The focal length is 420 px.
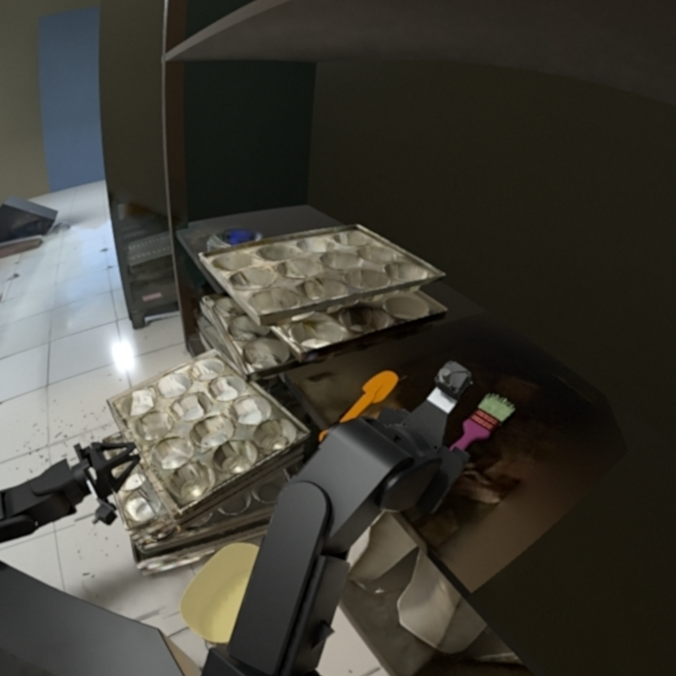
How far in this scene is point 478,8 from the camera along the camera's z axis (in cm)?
27.8

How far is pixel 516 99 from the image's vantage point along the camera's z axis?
62.6 cm

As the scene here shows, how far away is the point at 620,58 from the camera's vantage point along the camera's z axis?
0.289 m

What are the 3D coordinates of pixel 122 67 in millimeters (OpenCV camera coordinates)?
(-670, -844, 997)

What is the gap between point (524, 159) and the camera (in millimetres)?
654

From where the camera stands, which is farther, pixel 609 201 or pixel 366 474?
pixel 609 201

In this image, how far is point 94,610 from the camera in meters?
0.447

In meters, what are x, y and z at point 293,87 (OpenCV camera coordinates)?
(-0.145, -0.772, 1.135)

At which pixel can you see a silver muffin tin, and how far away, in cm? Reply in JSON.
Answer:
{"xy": [197, 402], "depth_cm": 78.7}

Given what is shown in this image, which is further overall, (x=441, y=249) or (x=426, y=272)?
(x=441, y=249)

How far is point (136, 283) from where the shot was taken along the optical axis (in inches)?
55.13

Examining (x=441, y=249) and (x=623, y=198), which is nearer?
(x=623, y=198)

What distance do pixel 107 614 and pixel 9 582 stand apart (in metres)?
0.202

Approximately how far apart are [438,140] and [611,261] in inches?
17.76

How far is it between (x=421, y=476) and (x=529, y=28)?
43.5 cm

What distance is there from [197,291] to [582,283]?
1127mm

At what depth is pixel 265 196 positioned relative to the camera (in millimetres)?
1289

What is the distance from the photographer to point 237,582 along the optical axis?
2.156ft
